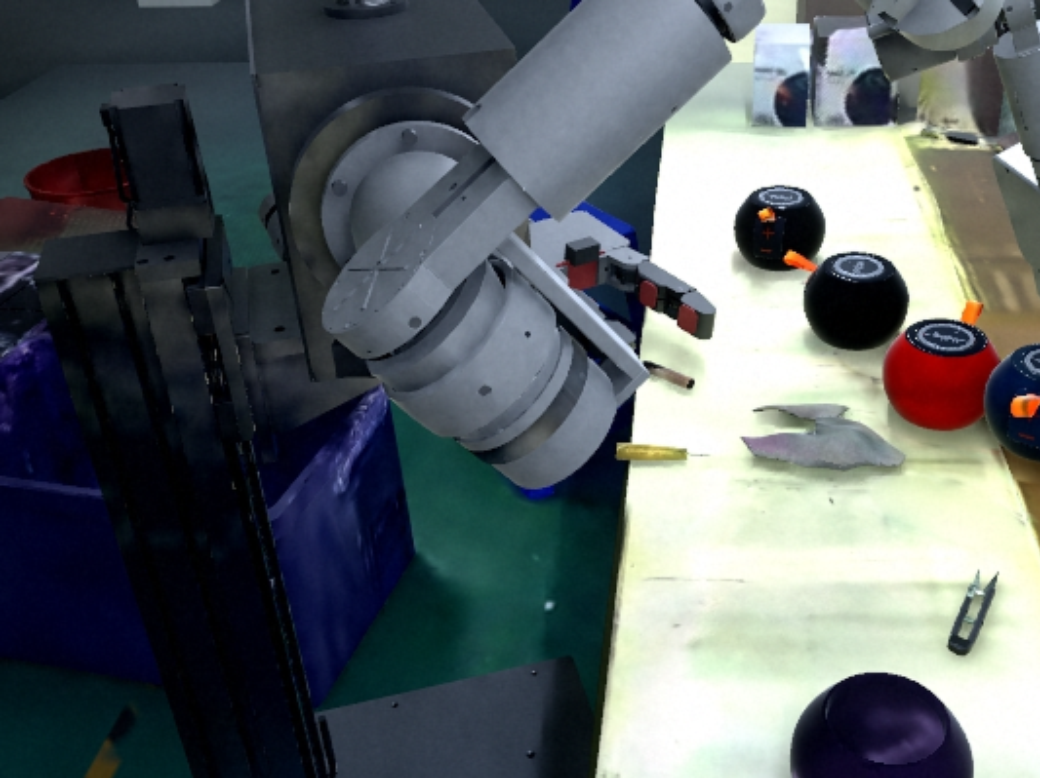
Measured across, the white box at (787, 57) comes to 0.1 metres.
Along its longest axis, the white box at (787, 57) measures 0.2 metres.
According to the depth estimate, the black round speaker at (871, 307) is 1.4 metres from the camera.
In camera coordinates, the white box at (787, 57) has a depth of 2.2 metres.
